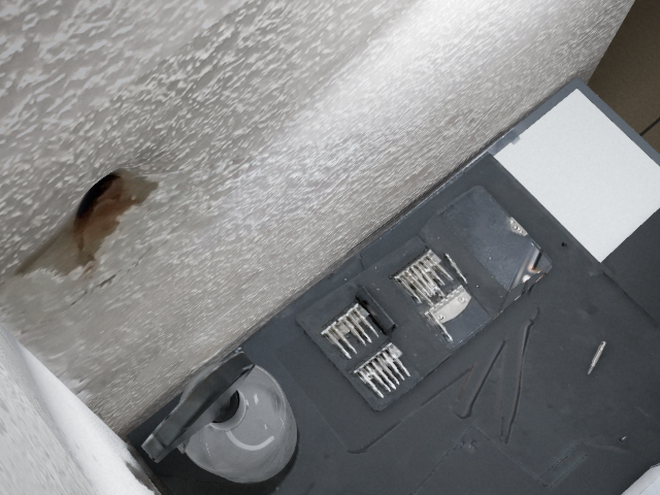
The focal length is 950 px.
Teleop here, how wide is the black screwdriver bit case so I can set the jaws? About 101 millimetres.
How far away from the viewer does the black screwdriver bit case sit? It's about 802 millimetres away.
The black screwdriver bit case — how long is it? Roughly 203 millimetres.
